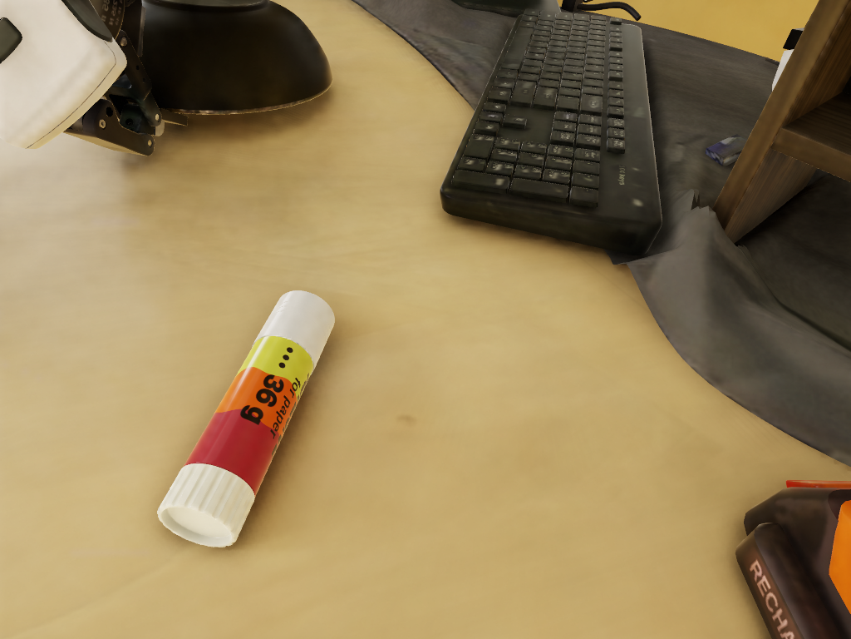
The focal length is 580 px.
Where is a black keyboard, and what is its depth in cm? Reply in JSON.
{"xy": [551, 174], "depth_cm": 38.1}
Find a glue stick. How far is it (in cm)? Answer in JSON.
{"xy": [249, 436], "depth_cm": 21.4}
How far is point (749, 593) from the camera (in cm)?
21.7
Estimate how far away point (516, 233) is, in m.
0.376
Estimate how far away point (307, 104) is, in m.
0.486
